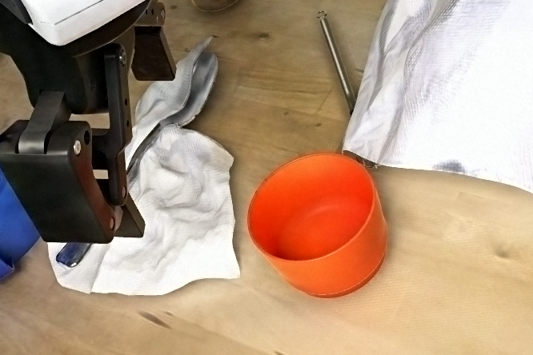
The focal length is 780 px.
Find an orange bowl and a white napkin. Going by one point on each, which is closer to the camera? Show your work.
Orange bowl: pixel (294, 220), depth ≈ 47.8 cm
White napkin: pixel (194, 166), depth ≈ 52.9 cm
Depths: 47.8 < 52.9
Closer: orange bowl
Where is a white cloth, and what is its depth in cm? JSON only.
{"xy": [486, 7], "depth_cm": 40.0}
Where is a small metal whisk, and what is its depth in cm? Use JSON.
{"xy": [328, 31], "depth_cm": 58.1}
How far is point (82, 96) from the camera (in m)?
0.293
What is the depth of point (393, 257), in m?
0.455
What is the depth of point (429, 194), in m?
0.475
